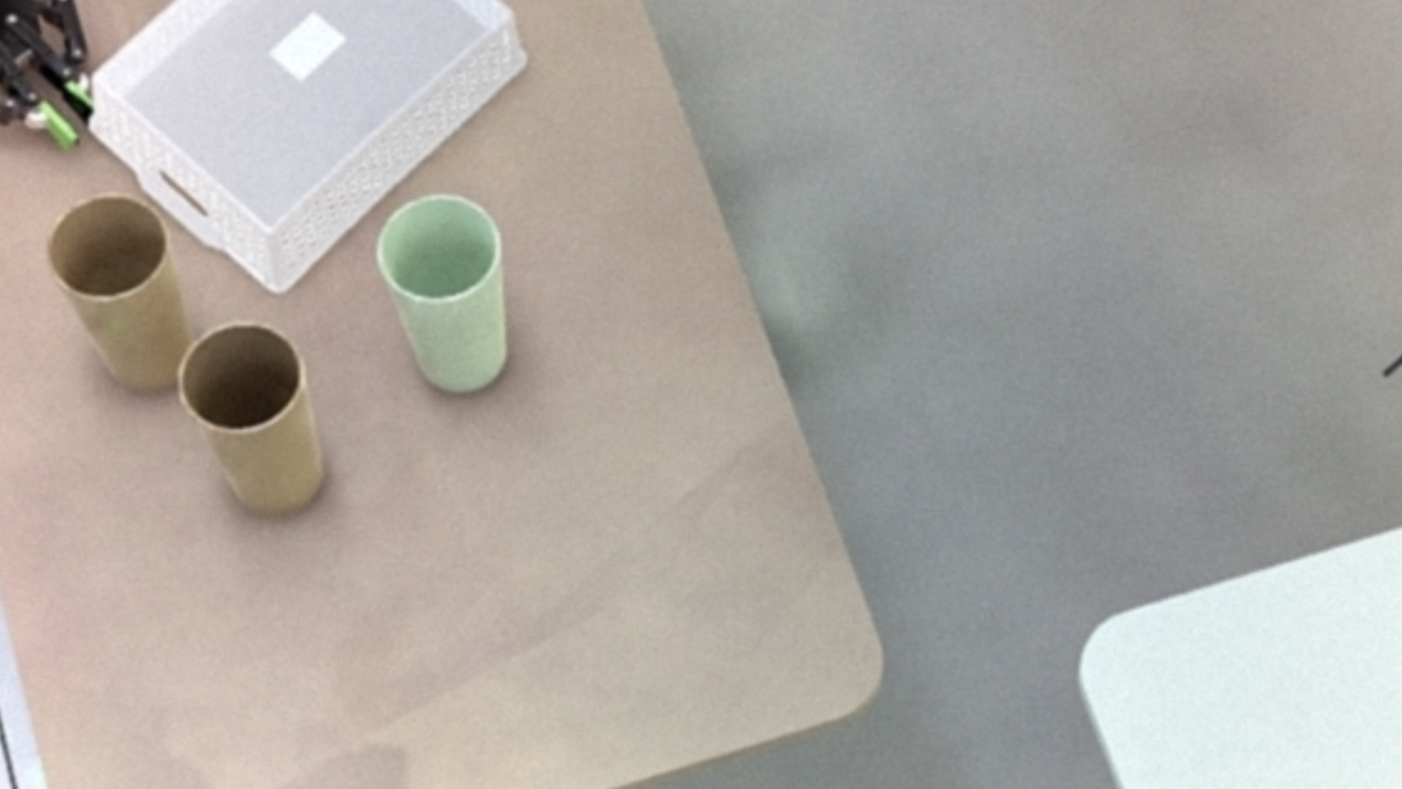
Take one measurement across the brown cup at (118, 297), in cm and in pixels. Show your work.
True span: about 8.0 cm
Opposite edges: (81, 320), (174, 263)
Apparent span = sqrt((174 - 81)^2 + (320 - 263)^2) = 109 px
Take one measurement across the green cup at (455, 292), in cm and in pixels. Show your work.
True span: about 8.0 cm
Opposite edges: (391, 297), (502, 289)
Apparent span = sqrt((502 - 391)^2 + (297 - 289)^2) = 111 px
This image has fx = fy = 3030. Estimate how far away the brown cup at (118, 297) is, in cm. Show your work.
Distance from the camera = focal length * true span / apparent span = 3030 * 8.0 / 109 = 222.4 cm
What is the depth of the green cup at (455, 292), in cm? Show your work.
Distance from the camera = focal length * true span / apparent span = 3030 * 8.0 / 111 = 218.4 cm
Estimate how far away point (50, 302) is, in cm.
231.9
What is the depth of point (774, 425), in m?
2.279
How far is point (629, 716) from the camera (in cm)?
218.2
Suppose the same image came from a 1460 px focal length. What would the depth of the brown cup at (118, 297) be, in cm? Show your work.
Distance from the camera = focal length * true span / apparent span = 1460 * 8.0 / 109 = 107.2 cm
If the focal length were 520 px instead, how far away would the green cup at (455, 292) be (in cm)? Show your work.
Distance from the camera = focal length * true span / apparent span = 520 * 8.0 / 111 = 37.5 cm
